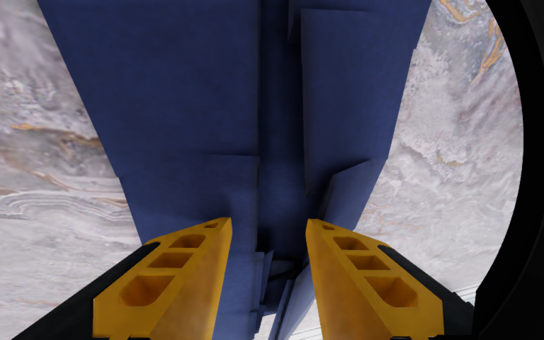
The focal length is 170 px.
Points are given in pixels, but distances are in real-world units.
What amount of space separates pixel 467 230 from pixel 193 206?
1.051 ft

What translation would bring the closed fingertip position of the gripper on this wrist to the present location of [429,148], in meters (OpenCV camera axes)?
(0.125, -0.049, 0.035)

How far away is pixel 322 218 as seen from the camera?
9.3cm

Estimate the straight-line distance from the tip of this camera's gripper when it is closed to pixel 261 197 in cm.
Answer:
2.2

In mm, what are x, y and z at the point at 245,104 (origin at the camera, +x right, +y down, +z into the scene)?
(-12, -31, 79)

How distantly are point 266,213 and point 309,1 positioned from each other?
4.47 inches

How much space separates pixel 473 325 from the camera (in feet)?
0.04

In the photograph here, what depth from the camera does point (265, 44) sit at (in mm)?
75

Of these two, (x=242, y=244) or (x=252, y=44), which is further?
(x=242, y=244)

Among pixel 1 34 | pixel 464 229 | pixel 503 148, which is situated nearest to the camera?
pixel 1 34

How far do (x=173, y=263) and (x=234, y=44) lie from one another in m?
0.09

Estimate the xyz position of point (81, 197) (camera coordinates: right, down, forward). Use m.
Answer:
(-0.108, 0.016, 0.095)

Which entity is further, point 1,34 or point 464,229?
point 464,229

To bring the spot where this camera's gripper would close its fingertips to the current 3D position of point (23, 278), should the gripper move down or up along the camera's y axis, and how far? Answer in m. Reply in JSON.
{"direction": "down", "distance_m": 0.041}

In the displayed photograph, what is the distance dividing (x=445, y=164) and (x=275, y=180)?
0.498ft

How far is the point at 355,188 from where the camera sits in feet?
0.34

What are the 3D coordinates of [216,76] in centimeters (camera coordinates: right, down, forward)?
(-2.4, -4.0, 7.2)

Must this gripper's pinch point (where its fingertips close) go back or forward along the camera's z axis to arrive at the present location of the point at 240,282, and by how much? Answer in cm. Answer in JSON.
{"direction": "forward", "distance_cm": 2.7}

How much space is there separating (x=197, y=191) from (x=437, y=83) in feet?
0.53

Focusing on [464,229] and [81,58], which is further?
[464,229]

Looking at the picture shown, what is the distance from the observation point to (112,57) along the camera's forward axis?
64mm

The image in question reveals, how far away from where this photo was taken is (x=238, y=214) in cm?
10.0

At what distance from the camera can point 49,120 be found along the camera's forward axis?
0.250ft

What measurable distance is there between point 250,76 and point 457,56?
127 millimetres

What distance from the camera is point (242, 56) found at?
0.07 m

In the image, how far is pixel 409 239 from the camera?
7.61 inches

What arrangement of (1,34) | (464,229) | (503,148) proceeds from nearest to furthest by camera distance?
(1,34)
(503,148)
(464,229)
